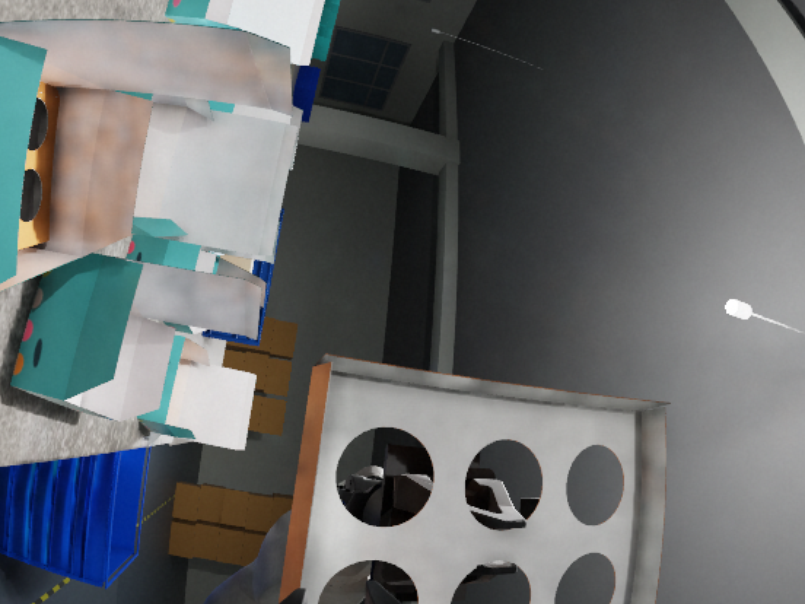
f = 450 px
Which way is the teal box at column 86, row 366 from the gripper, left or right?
left
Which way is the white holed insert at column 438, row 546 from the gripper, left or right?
right
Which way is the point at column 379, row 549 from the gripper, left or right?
right
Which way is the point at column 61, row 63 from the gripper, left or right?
left
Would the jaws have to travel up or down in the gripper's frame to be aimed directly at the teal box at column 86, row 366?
up
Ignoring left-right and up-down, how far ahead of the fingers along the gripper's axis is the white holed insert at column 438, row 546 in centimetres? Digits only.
6
